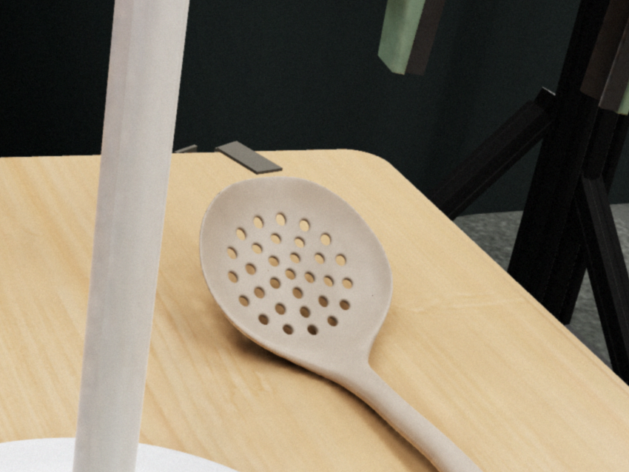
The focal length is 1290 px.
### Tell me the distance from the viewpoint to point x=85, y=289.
63.4cm.

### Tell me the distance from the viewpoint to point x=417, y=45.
47.7cm.

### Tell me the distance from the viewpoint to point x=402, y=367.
62.1cm.

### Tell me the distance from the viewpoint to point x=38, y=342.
58.7cm.

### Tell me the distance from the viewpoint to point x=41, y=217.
69.3cm.

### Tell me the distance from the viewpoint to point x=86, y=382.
37.2cm.

